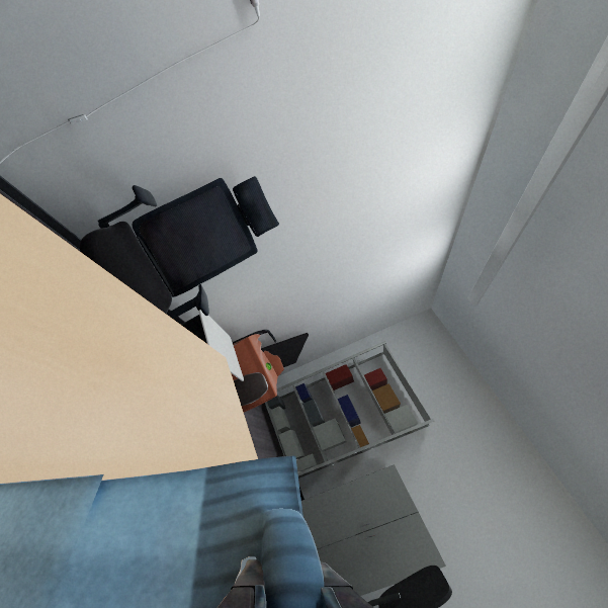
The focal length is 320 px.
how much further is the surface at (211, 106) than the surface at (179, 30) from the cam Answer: It's 26.5 centimeters farther away.
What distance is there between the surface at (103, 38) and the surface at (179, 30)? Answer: About 28.0 centimeters apart.
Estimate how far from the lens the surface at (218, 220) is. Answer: Roughly 172.1 centimeters from the viewpoint.
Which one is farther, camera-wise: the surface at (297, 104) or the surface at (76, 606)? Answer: The surface at (297, 104) is deeper.
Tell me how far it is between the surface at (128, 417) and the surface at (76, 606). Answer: I get 36.6 centimeters.
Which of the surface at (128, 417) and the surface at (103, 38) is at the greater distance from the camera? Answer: It would be the surface at (103, 38).
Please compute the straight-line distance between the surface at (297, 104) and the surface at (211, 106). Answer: It's about 43.6 centimeters.
